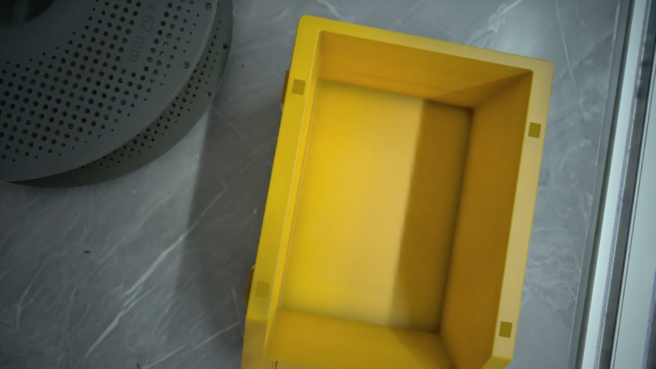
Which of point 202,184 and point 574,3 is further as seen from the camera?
point 574,3

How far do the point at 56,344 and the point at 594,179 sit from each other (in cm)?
33.3

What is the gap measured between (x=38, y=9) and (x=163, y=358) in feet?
0.707

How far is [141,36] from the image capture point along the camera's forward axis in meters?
0.262

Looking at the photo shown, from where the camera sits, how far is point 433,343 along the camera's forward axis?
31.4 cm

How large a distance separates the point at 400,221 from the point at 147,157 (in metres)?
0.151

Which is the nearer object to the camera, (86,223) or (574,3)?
(86,223)

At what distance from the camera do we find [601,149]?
34.6 centimetres

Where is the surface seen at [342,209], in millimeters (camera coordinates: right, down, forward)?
(8, 15, 327)

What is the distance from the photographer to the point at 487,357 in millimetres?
254

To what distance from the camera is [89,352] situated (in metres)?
0.318

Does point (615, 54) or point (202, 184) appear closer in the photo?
point (202, 184)

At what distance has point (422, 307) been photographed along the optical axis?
0.326 metres

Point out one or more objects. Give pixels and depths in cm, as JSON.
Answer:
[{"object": "yellow bin", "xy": [418, 206], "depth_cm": 33.0}]

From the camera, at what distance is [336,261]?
0.325 m

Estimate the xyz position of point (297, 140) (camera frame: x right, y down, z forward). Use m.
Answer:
(-0.014, -0.020, 0.251)

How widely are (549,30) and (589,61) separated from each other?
1.26 inches

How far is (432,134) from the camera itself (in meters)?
0.333
